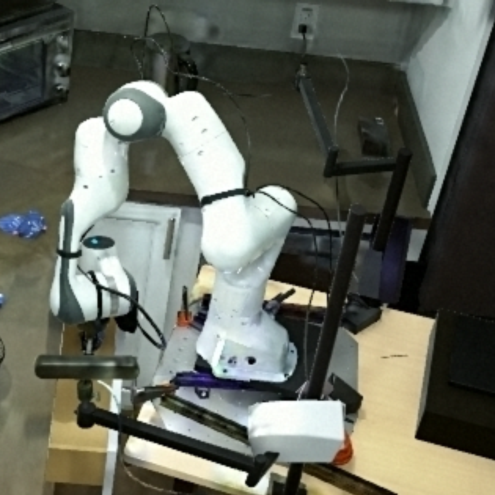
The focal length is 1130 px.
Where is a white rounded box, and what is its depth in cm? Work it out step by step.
Position in the image: (280, 429)
Endpoints: (248, 421), (344, 421)
Size in pixels = 344 - 248 = 96 px
Actual size: about 16.8 cm
Depth = focal length * actual size / size in pixels = 1130 * 16.8 / 96 = 197.8 cm
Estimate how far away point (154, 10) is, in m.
3.296
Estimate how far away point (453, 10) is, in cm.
296.3
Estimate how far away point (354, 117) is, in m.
3.344
